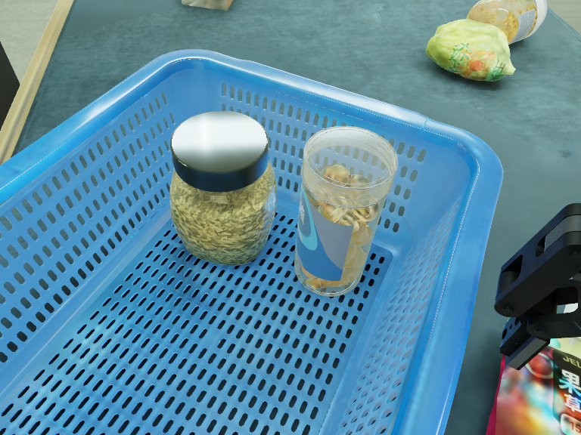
[request] Quick one: depth of the yellow pouch @ <475, 47>?
[reply] 51.6 cm
[request] What is the distance between the seed jar @ <247, 217> and the yellow pouch @ <475, 47>, measured point to point?
[reply] 38.1 cm
[request] The blue basket @ <419, 271> to the clear jar @ <327, 256>, how far?
[reply] 6.2 cm
